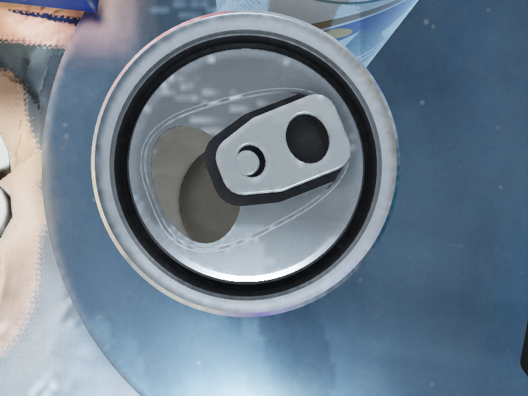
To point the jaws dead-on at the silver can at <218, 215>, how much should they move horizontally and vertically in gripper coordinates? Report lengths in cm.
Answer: It's 1.3 cm to the left and 4.2 cm down.
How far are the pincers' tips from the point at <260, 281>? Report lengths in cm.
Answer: Looks like 2.5 cm.
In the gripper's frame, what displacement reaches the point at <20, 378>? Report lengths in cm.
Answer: Using the gripper's own axes, the move from the fingertips to the point at <20, 378> is 9.0 cm to the left, 10.5 cm down and 12.6 cm forward.
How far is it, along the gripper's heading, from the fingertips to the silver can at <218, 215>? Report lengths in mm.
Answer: Roughly 137 mm.
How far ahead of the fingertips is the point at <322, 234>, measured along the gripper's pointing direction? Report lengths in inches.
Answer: Something like 1.0 in.
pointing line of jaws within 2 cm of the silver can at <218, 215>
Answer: No
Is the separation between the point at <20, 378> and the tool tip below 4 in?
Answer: No
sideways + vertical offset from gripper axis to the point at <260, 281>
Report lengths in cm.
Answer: Aligning the claw with the point at <260, 281> in the gripper's own frame takes 0.1 cm to the right and 1.0 cm down.
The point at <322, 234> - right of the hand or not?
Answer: Yes
